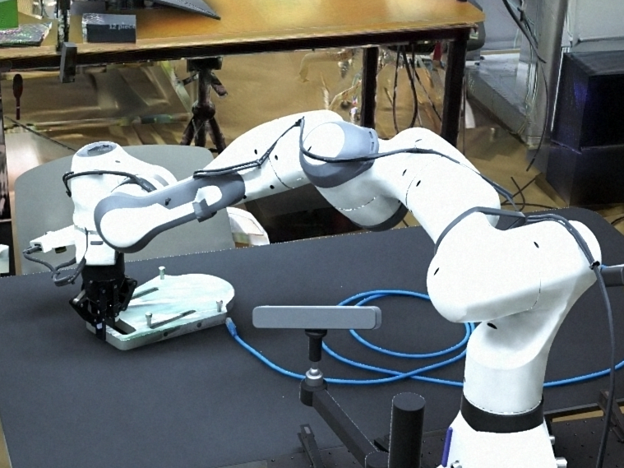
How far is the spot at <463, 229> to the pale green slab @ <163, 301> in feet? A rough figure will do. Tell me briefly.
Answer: Roughly 3 feet.
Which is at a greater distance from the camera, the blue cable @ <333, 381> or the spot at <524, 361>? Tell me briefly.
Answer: The blue cable @ <333, 381> sits farther back.
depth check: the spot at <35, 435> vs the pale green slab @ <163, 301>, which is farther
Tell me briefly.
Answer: The pale green slab @ <163, 301> is further away.
